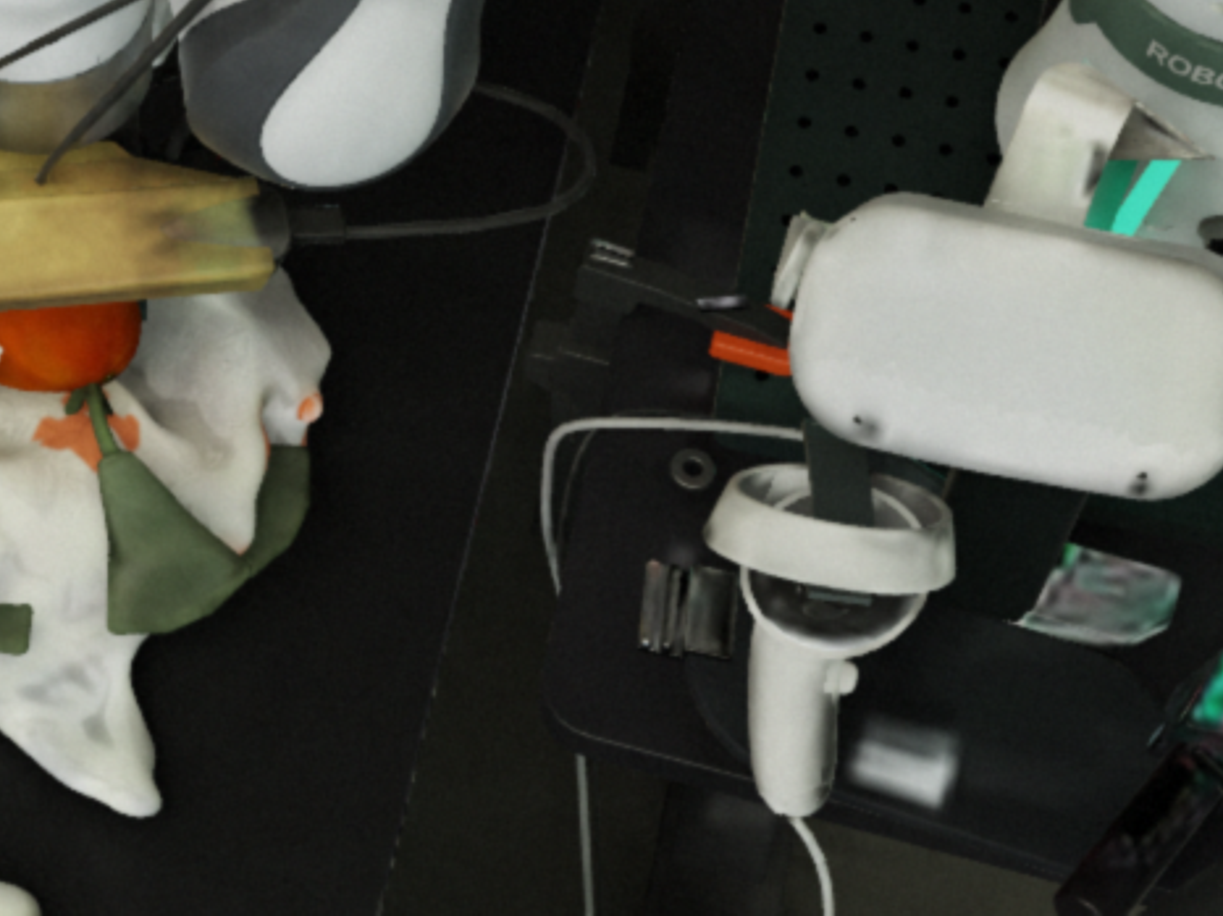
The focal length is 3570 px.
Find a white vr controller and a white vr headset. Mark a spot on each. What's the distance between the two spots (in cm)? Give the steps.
White vr controller: at (796, 625), depth ~ 134.6 cm
White vr headset: at (988, 381), depth ~ 127.2 cm
Difference in the image plane ~ 11.2 cm
Depth difference = 134.6 - 127.2 = 7.4 cm
Straight-line distance = sqrt(difference in the image plane**2 + depth difference**2) = sqrt(11.2**2 + 7.4**2) = 13.4 cm
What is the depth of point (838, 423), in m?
1.296
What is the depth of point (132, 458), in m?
1.447
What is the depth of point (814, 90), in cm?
158.4
